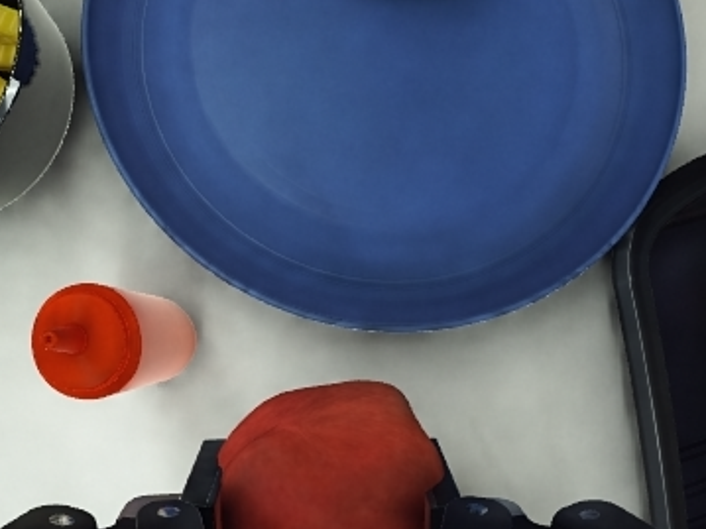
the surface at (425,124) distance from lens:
30.0 centimetres
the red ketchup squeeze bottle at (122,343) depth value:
20.0 centimetres
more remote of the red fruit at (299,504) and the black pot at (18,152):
The black pot
